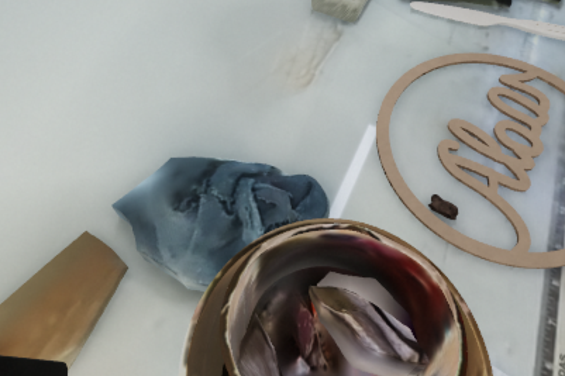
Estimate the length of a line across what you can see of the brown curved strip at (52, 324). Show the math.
True size ≈ 5.4 cm
Edges: (19, 287), (78, 354)
Apparent size = √((78 − 19)² + (354 − 287)²) = 89 px
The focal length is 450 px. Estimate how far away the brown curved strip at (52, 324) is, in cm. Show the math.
Depth = focal length × true size ÷ apparent size = 450 × 5.4 ÷ 89 = 27.3 cm
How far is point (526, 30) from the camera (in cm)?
40.7
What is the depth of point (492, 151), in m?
0.334
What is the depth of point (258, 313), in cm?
20.4
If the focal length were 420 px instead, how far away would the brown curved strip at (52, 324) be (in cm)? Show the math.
Depth = focal length × true size ÷ apparent size = 420 × 5.4 ÷ 89 = 25.5 cm
